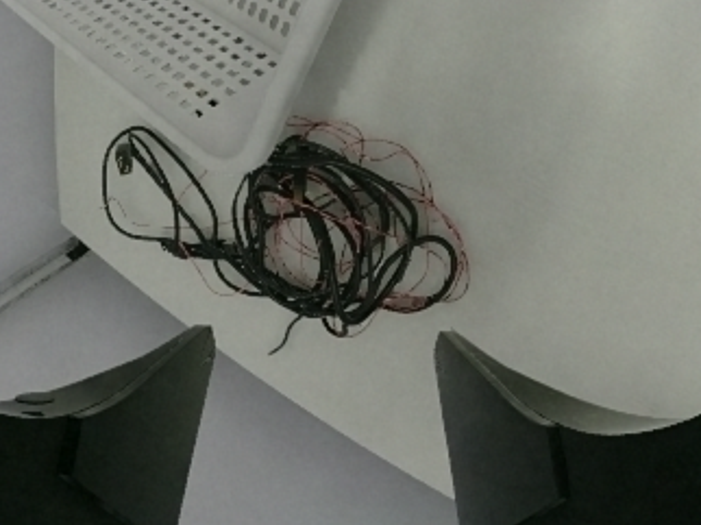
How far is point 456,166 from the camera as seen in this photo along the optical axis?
0.310 metres

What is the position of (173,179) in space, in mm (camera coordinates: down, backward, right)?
(-77, -439, -167)

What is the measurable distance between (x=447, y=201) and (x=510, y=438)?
252 mm

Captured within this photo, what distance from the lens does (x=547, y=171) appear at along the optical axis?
283 millimetres

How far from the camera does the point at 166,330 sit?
61.8 centimetres

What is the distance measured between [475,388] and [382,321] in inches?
11.81

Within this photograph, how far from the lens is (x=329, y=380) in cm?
48.2

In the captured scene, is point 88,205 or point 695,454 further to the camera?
point 88,205

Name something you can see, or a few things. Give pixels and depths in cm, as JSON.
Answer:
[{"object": "long black data cable", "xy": [225, 247], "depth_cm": 44.0}, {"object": "white plastic basket", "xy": [257, 127], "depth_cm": 22.9}]

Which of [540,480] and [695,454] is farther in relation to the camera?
[540,480]

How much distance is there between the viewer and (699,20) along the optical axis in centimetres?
19.6

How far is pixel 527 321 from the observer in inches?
13.57

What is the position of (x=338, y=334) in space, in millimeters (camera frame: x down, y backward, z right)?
(58, -393, -9)

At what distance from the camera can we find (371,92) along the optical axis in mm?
309

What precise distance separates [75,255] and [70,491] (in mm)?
607

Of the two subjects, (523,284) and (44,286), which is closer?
(523,284)

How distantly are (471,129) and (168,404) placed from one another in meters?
0.247

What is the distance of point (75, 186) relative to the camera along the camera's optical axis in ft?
1.739
